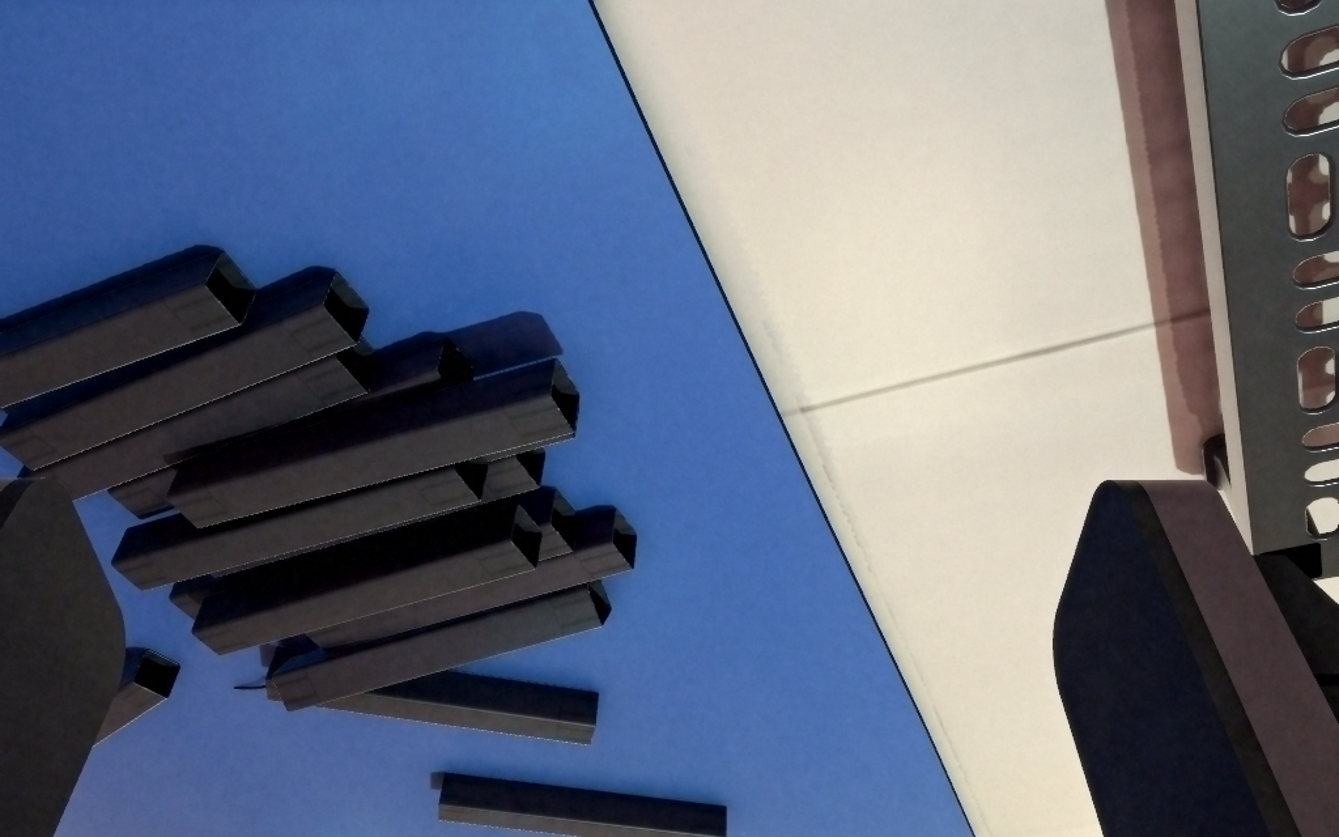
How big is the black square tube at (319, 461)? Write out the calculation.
Real size ≈ 16.8 cm
Opposite edges: (171, 502), (577, 391)
Size in the image = √((577 − 171)² + (502 − 391)²) = 421 px
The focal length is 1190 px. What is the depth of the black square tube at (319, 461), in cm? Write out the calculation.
Distance = focal length × real size ÷ size in the image = 1190 × 16.8 ÷ 421 = 47.5 cm
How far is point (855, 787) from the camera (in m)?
0.691
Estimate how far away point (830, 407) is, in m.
0.484
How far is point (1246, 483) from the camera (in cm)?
41.9
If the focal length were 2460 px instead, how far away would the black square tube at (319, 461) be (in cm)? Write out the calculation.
Distance = focal length × real size ÷ size in the image = 2460 × 16.8 ÷ 421 = 98.2 cm
